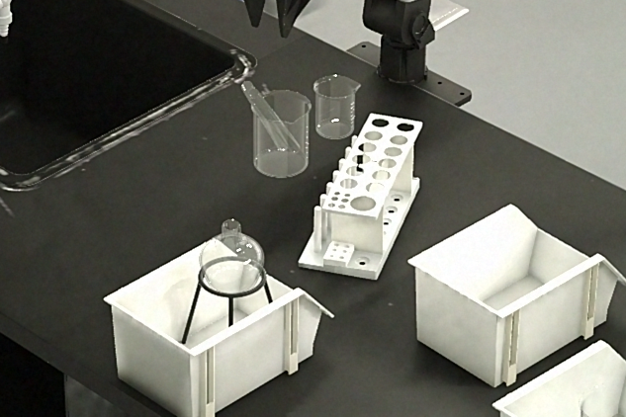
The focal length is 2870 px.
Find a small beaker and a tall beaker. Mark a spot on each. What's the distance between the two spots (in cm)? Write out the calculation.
Small beaker: pixel (332, 118), depth: about 375.5 cm
Tall beaker: pixel (286, 150), depth: about 367.4 cm
Gap across the image: about 7.4 cm
Depth gap = 375.5 - 367.4 = 8.1 cm
Distance = sqrt(gap across the image^2 + depth gap^2) = sqrt(7.4^2 + 8.1^2) = 11.0 cm
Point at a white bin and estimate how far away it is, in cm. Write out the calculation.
Pixel: (544, 291)
Opposite edges: (423, 343), (578, 251)
Size in the image = sqrt((578 - 423)^2 + (343 - 251)^2) = 180 px
True size: about 22.6 cm
Distance = focal length * true size / size in the image = 2870 * 22.6 / 180 = 360.3 cm
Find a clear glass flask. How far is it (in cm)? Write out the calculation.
Pixel: (233, 257)
Opposite edges: (209, 240), (255, 285)
Size in the image = sqrt((255 - 209)^2 + (285 - 240)^2) = 64 px
True size: about 7.3 cm
Distance = focal length * true size / size in the image = 2870 * 7.3 / 64 = 327.4 cm
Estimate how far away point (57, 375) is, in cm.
370.9
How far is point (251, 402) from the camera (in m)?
3.305
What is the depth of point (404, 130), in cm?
379.5
